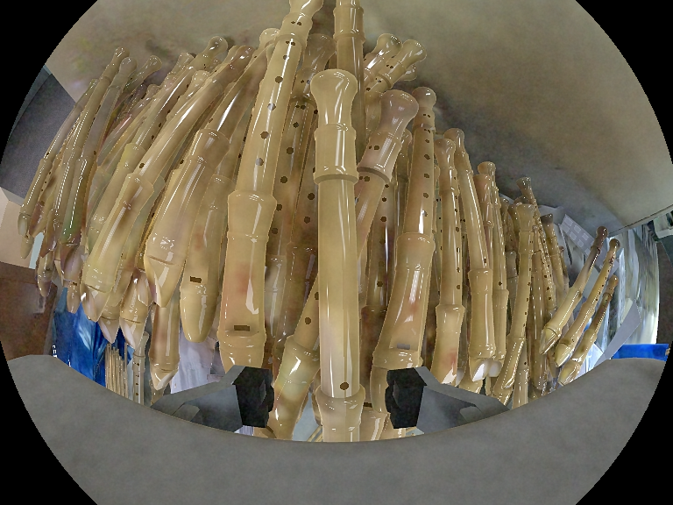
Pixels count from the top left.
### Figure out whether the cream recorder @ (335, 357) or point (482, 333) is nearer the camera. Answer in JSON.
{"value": "cream recorder @ (335, 357)"}

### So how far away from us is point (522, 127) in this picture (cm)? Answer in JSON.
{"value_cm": 23.1}

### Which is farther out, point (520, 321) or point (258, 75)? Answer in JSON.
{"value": "point (520, 321)"}

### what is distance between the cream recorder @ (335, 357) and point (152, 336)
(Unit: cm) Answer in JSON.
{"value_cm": 17.0}

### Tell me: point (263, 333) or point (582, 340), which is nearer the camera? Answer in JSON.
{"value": "point (263, 333)"}

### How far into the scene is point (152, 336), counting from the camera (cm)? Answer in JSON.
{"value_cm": 16.1}

